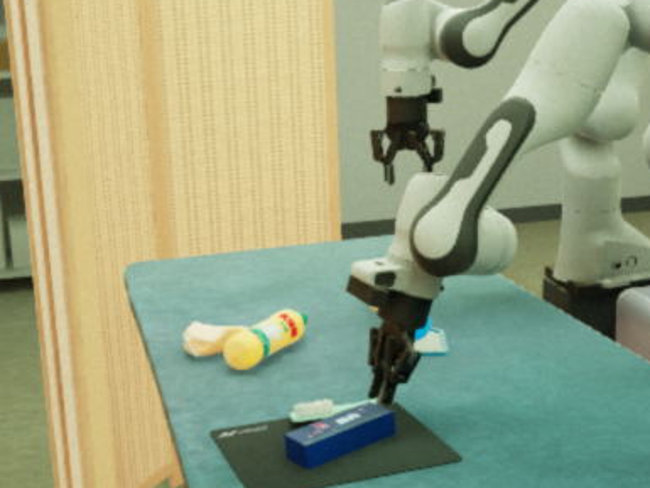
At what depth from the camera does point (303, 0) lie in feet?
10.286

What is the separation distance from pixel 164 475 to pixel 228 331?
119.0cm

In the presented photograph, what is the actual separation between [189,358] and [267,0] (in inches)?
50.87

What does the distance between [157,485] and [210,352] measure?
1.319m

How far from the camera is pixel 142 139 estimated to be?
302.5 centimetres

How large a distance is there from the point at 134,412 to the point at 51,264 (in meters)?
1.005

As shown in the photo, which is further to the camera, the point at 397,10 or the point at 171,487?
the point at 171,487

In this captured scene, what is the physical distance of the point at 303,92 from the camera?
3187 mm

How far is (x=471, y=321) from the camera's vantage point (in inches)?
88.48

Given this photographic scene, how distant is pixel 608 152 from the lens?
2.412 meters

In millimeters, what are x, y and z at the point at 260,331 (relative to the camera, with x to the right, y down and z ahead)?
(-108, 147, 2054)

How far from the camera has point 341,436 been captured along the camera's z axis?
5.475 ft

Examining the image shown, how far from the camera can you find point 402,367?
1763 millimetres

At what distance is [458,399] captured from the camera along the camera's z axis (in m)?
1.872

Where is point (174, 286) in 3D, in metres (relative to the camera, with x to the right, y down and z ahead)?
(-0.315, 0.088, 2.558)

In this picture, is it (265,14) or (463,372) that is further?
(265,14)

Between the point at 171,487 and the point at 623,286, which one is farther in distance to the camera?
the point at 171,487
